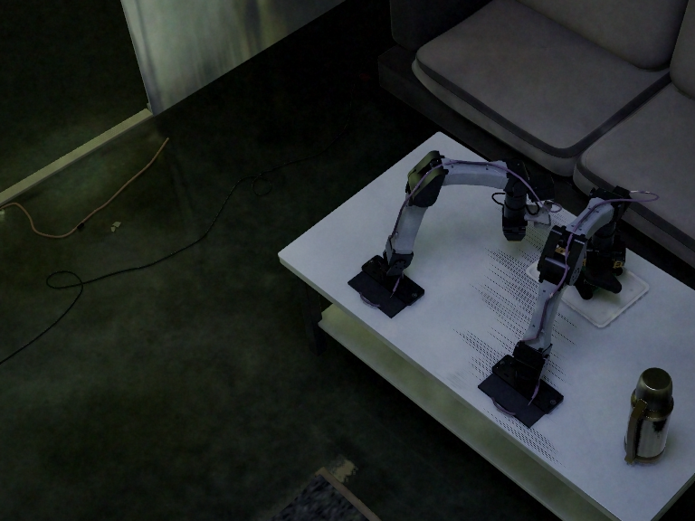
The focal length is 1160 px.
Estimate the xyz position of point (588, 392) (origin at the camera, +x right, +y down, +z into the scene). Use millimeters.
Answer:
(631, 344, 3047)

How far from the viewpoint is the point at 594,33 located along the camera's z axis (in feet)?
12.959

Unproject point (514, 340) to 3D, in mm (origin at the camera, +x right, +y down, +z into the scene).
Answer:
(455, 218, 3172)

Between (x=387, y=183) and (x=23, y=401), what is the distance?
53.86 inches

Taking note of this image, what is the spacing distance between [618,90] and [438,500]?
58.81 inches

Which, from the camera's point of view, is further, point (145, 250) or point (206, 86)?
point (206, 86)

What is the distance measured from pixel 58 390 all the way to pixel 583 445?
68.49 inches

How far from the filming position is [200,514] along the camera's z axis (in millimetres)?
3438

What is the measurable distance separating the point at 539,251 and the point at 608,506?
83.1 cm

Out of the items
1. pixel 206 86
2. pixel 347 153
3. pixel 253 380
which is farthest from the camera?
pixel 206 86

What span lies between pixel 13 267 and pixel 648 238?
2185mm

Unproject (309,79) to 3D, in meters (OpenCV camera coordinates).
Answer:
(-0.154, -0.726, 4.662)

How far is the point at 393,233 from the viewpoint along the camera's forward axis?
3157 mm

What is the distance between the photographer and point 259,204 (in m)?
4.235

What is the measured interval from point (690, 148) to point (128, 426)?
6.464ft

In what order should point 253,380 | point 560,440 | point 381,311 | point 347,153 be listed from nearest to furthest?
1. point 560,440
2. point 381,311
3. point 253,380
4. point 347,153

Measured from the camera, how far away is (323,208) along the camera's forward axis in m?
4.198

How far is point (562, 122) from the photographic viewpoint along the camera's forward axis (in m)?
3.793

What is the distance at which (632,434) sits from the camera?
2.780m

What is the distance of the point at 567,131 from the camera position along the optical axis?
3.773 meters

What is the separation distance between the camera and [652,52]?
382.8cm

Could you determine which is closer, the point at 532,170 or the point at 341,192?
the point at 532,170

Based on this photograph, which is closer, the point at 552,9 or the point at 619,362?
the point at 619,362
